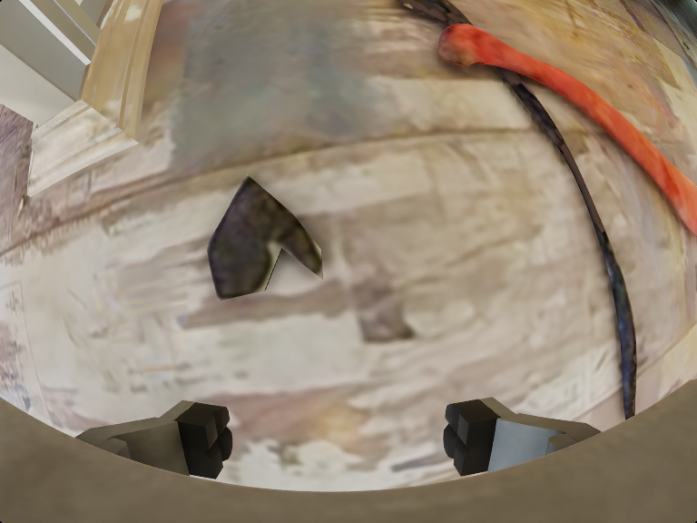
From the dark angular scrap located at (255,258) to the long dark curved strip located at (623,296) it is 8.0 inches.
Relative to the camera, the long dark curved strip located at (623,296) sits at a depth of 4.9 inches.
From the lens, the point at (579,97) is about 5.0 inches away.
